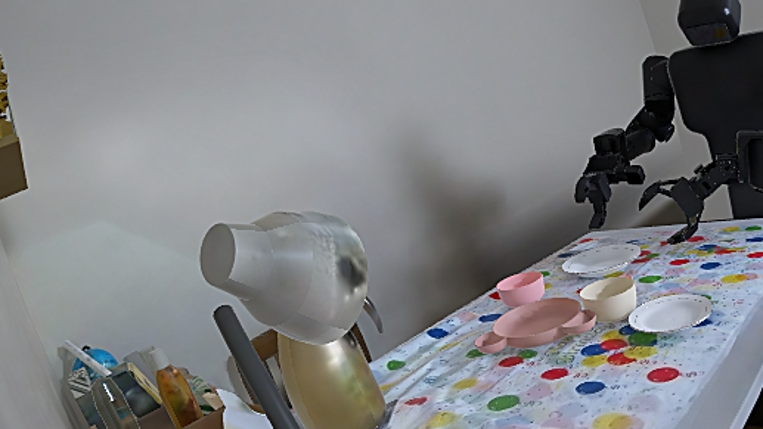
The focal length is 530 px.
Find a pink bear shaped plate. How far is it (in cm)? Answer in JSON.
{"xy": [506, 328], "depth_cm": 104.9}
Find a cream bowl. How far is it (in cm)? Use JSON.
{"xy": [607, 301], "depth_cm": 90.5}
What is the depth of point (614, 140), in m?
1.429
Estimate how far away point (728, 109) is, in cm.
115.4
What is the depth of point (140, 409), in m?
1.008
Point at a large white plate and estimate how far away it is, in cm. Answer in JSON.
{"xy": [627, 252], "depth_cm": 124.5}
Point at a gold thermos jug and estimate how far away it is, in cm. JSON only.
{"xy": [329, 413], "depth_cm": 77.1}
